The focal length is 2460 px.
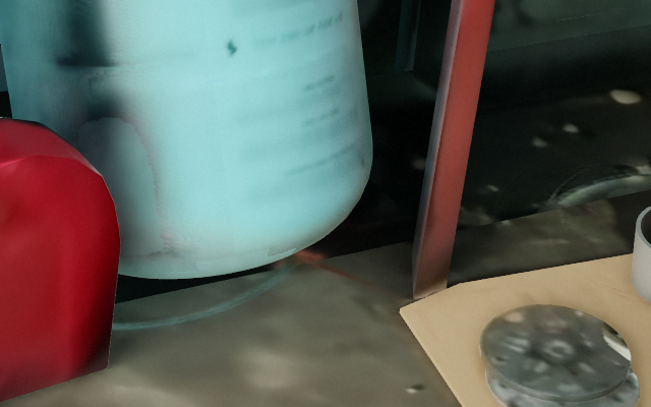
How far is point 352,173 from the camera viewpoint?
1.56m

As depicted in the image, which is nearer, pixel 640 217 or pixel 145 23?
pixel 145 23

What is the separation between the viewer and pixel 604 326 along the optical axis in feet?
5.23

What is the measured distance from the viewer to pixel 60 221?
144.1 centimetres

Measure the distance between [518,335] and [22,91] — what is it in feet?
1.15

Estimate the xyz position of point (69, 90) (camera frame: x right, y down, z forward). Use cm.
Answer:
(-15.6, -6.9, 150.0)

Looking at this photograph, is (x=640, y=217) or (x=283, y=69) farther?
(x=640, y=217)

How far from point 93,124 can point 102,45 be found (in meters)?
0.05

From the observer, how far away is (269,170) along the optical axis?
4.957 feet

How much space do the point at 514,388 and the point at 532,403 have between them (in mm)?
17

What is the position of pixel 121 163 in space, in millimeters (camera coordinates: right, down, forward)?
(-125, -25, 1503)

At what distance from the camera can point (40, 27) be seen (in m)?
1.50

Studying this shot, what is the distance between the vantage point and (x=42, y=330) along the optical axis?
4.852 ft

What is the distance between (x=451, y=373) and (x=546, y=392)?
63 mm

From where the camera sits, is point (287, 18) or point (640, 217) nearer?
point (287, 18)

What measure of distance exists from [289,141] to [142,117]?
9.3 cm

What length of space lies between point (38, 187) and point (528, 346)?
1.135ft

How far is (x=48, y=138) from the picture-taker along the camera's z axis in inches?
56.43

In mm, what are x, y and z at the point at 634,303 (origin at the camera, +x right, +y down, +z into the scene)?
(205, 67, 1632)

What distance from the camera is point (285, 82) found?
1.50 m

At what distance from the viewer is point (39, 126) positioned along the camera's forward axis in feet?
4.74
